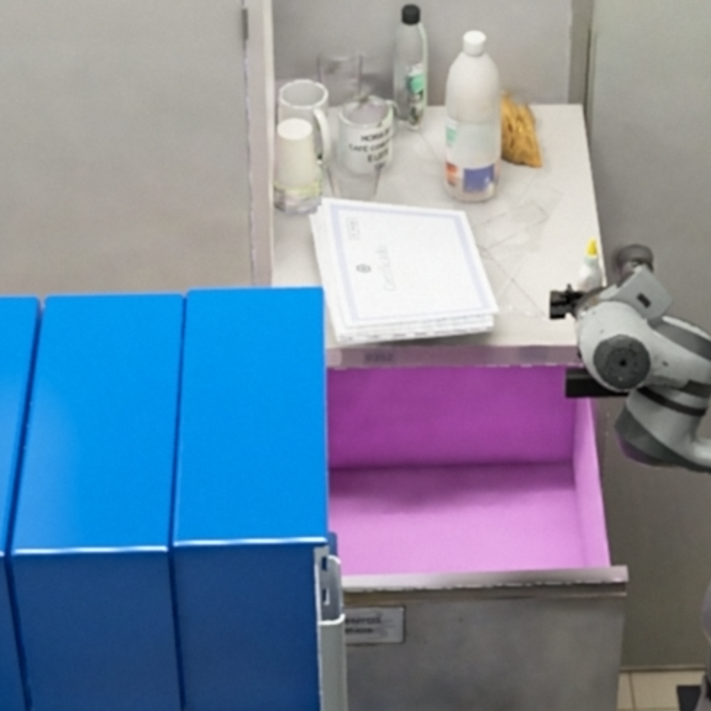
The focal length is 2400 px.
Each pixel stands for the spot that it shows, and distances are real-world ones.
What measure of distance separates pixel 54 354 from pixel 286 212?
1.29 m

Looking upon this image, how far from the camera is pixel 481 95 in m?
3.40

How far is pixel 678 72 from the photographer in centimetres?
368.6

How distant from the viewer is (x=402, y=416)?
3.51 meters

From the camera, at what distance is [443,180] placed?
140.31 inches

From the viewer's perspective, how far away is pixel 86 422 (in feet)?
7.15

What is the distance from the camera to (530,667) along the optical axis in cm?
310.6

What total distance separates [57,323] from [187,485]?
25.9cm

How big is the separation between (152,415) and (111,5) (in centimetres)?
105.6

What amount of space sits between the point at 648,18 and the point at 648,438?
2.991 feet

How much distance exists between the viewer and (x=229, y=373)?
2.23m

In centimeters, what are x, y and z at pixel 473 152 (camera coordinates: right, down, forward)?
(17.0, -29.3, 345.6)

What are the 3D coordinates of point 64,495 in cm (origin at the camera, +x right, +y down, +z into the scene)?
(-25.2, 12.1, 210.7)

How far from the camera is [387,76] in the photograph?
368.0 cm
